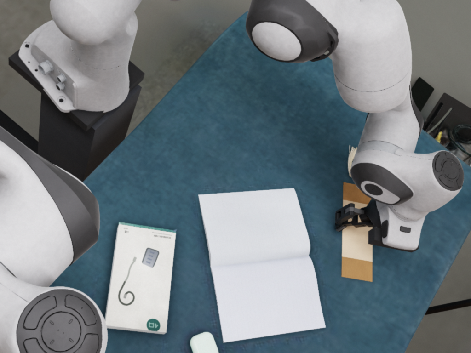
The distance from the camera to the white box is 1.2 m.
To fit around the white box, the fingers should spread 0.1 m.
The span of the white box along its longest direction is 0.2 m.
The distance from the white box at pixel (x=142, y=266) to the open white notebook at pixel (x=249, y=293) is 0.2 m.
